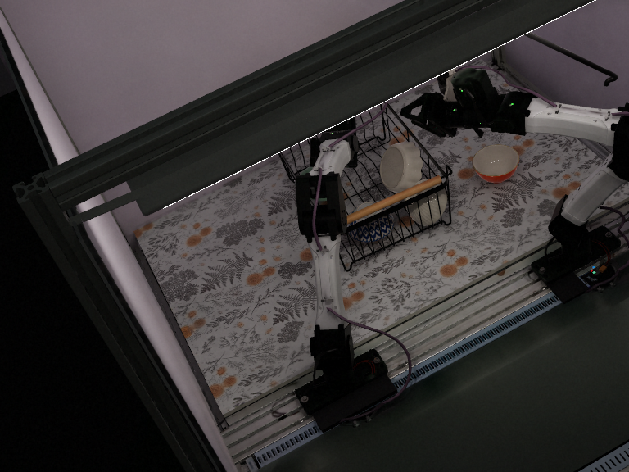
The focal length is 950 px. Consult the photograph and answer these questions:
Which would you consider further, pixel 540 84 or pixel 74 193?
pixel 540 84

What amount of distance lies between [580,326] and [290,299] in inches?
26.53

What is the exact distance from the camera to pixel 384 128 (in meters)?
2.570

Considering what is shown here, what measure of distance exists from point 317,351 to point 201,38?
0.845 m

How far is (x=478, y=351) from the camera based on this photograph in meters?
2.051

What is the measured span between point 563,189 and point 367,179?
0.504 metres

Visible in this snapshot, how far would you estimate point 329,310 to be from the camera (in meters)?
1.952

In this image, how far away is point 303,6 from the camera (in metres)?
2.386

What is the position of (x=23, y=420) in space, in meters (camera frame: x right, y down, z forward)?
(-0.979, 0.621, 3.193)

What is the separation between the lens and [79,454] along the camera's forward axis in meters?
3.046

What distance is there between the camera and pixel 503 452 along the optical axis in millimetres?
1872

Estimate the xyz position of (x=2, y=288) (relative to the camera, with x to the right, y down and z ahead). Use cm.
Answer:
(-120.7, 20.1, 366.9)

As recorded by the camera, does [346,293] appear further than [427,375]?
Yes

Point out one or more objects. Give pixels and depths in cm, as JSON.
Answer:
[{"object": "black wire dish rack", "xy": [432, 181], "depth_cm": 216.1}, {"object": "bowl", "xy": [492, 159], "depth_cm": 241.6}]

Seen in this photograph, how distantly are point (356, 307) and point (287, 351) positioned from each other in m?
0.192

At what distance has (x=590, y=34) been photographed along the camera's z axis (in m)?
2.288

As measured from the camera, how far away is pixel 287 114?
4.176ft
